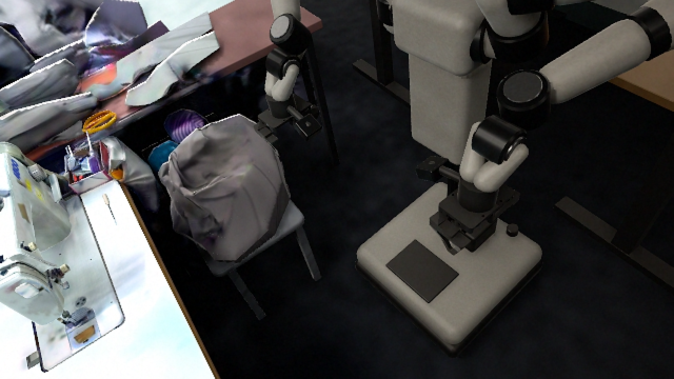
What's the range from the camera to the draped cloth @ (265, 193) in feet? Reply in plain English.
The depth of the draped cloth @ (265, 193) is 5 feet.
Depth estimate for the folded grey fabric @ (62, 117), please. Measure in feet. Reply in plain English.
From the lens, the folded grey fabric @ (62, 117) is about 4 feet away.
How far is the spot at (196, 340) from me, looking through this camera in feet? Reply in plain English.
The distance between the lens and the spot at (196, 340) is 3 feet.
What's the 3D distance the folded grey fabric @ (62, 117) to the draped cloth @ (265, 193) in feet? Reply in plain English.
A straight line from the folded grey fabric @ (62, 117) to the draped cloth @ (265, 193) would be 2 feet long.
